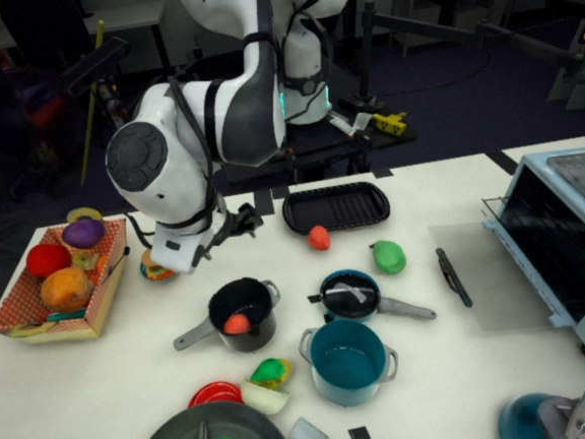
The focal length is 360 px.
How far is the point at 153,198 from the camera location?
0.36 meters

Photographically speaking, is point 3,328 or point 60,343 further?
point 60,343

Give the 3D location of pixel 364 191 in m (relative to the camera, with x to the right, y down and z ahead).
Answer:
(0.185, -0.074, 0.951)

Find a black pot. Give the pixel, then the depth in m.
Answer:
(264, 301), 0.693 m

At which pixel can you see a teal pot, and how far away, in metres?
(345, 362), 0.626 metres

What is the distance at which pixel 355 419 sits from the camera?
0.56 meters

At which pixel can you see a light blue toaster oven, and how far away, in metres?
(540,236), 0.754 metres

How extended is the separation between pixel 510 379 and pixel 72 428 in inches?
28.20

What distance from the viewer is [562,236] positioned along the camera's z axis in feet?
2.46

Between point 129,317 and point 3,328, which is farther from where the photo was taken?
point 129,317

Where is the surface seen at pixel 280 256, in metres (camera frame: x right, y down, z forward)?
(-0.028, 0.084, 0.814)

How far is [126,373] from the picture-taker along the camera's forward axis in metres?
0.63

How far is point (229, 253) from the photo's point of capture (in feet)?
2.72

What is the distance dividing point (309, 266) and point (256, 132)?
0.45m

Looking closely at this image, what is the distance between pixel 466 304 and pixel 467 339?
0.06m

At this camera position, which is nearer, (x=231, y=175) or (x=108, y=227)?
(x=108, y=227)

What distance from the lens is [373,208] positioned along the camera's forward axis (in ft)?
2.98

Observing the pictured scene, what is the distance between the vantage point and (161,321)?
2.314 feet

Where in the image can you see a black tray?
[325, 208]

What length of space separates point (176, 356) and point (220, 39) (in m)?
1.48

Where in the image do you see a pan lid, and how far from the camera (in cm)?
(344, 304), 66.7 cm

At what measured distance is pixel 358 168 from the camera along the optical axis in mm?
1116
